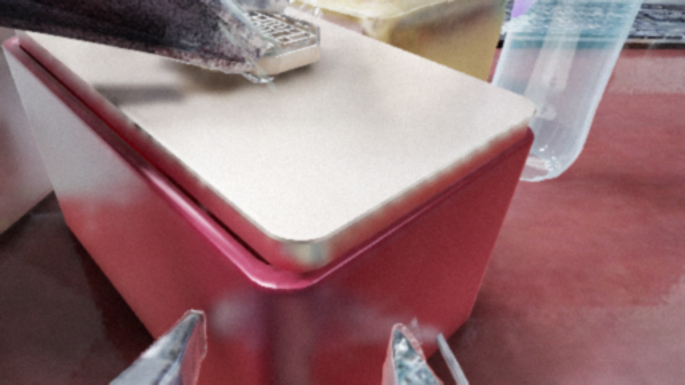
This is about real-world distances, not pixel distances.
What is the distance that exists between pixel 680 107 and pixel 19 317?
43.7 cm

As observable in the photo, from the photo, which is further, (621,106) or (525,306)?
(621,106)

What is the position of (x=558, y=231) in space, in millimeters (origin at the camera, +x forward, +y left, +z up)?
(223, -104, -19)

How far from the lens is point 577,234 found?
222mm

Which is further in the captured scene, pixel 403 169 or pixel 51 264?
pixel 51 264

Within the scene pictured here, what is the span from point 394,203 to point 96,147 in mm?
78

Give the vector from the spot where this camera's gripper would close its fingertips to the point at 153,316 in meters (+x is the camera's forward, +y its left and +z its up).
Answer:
(0.039, 0.049, -0.004)

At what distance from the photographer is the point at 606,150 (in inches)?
11.54

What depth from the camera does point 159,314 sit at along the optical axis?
0.450 ft

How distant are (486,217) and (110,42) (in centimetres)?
10.5

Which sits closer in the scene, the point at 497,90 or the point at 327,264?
the point at 327,264

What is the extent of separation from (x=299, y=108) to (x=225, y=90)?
0.02m

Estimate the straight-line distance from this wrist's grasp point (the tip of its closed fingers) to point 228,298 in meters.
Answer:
0.02

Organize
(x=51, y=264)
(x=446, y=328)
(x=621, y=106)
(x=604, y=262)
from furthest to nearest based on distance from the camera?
(x=621, y=106) > (x=604, y=262) > (x=51, y=264) > (x=446, y=328)

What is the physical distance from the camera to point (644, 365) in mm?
165

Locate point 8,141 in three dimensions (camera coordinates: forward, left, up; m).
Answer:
(0.182, 0.132, 0.020)

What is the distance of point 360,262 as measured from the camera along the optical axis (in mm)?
87

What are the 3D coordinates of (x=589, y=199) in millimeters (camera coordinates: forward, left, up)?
(247, -132, -4)

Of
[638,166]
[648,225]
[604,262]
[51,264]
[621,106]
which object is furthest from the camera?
[621,106]

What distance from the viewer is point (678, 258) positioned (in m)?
0.21

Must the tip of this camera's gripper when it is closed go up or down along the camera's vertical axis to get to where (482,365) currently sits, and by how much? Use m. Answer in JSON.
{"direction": "down", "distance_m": 0.026}

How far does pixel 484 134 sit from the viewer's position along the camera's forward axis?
0.11m

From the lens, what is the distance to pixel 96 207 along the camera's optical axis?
0.469 feet

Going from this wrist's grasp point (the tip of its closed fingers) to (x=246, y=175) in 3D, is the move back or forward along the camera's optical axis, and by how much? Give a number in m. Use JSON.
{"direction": "back", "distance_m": 0.017}

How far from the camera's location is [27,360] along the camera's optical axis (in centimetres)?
14.9

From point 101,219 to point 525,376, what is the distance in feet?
0.49
